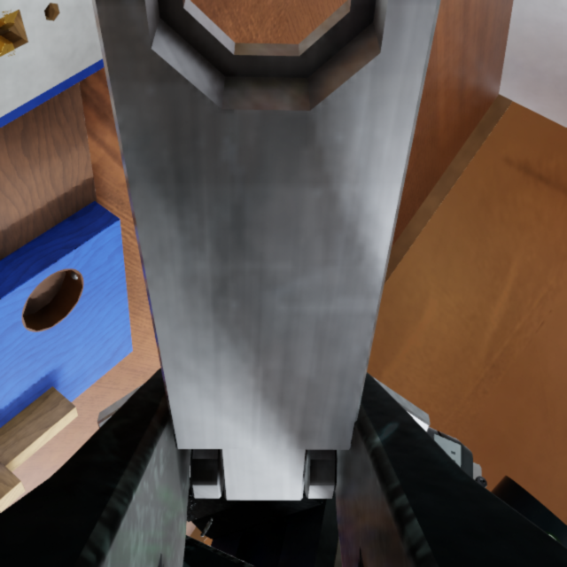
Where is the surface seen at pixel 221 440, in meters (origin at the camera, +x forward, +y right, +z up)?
(0.080, -0.008, -0.019)

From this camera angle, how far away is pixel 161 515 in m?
0.08

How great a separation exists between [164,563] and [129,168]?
0.05 metres

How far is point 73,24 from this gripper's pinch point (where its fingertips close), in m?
0.18

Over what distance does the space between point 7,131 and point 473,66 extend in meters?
0.61

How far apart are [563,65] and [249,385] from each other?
81.4 centimetres

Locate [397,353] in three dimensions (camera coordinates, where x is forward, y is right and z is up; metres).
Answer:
(0.870, 0.152, -0.093)

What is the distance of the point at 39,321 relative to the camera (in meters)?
0.31

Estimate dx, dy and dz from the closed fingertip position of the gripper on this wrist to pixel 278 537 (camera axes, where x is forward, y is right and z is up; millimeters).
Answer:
(171, 1, -88)

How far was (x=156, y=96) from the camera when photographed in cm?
4.5

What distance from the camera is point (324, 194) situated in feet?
0.17

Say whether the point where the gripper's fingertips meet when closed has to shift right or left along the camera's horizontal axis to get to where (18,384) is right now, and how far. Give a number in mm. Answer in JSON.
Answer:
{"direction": "left", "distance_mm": 125}

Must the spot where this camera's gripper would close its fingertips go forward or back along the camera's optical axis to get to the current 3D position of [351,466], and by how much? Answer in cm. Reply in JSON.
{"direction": "back", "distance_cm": 1.8}

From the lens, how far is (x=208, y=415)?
7.5 centimetres

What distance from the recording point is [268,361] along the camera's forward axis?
2.68 inches

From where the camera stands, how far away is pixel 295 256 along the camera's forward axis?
0.06m

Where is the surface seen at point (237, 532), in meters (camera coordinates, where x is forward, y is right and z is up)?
(0.284, -0.020, -0.109)

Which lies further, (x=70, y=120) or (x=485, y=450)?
(x=485, y=450)

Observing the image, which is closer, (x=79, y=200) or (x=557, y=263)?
(x=79, y=200)

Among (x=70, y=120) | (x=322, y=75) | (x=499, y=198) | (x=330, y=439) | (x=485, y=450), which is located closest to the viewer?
(x=322, y=75)

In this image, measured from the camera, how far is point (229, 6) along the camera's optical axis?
12.63 inches

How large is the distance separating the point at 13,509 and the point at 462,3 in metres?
0.63

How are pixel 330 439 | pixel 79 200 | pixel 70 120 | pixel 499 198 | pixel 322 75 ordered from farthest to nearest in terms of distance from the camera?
1. pixel 499 198
2. pixel 79 200
3. pixel 70 120
4. pixel 330 439
5. pixel 322 75

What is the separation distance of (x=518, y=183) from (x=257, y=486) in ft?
2.86

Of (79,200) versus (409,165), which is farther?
(409,165)

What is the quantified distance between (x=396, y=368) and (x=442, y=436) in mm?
650

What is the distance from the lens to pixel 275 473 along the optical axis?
0.282ft
